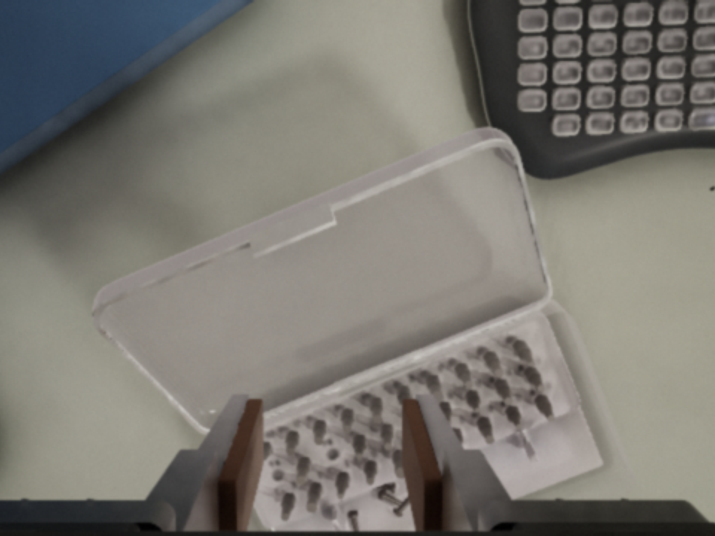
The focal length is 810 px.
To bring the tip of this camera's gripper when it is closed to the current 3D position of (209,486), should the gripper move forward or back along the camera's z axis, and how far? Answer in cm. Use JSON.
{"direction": "back", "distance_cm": 5.6}

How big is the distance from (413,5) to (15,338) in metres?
0.173

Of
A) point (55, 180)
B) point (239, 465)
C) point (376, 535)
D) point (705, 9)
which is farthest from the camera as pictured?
point (55, 180)

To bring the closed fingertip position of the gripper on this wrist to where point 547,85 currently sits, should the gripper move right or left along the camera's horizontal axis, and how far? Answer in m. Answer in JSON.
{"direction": "right", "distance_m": 0.062}

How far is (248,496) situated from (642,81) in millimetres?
171

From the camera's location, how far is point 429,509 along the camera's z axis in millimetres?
132

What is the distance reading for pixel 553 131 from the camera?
0.245 m

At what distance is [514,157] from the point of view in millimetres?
201

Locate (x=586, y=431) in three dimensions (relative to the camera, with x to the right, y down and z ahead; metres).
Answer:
(0.077, 0.055, 0.273)

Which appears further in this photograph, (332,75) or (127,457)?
(127,457)

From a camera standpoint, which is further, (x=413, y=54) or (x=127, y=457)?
(x=127, y=457)

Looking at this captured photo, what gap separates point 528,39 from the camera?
0.238 m

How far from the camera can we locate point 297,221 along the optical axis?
200mm

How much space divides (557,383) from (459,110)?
9.3cm

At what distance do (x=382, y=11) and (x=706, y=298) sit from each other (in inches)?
5.56

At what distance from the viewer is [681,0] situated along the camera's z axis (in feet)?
0.770

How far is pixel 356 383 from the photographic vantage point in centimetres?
25.4

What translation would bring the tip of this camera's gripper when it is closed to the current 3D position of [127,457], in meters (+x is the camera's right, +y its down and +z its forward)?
(-0.075, 0.031, 0.104)

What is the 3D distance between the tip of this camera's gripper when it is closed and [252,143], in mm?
116

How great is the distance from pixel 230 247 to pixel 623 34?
0.430 ft

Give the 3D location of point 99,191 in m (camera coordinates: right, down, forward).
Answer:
(-0.085, -0.025, 0.264)

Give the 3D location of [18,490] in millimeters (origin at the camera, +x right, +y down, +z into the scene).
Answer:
(-121, 79, 285)

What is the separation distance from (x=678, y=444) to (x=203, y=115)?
0.194 m

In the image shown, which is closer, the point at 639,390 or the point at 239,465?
the point at 239,465

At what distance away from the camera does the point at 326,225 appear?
0.197m

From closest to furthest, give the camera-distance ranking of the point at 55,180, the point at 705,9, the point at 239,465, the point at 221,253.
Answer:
the point at 239,465, the point at 221,253, the point at 705,9, the point at 55,180

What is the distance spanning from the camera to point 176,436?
11.04 inches
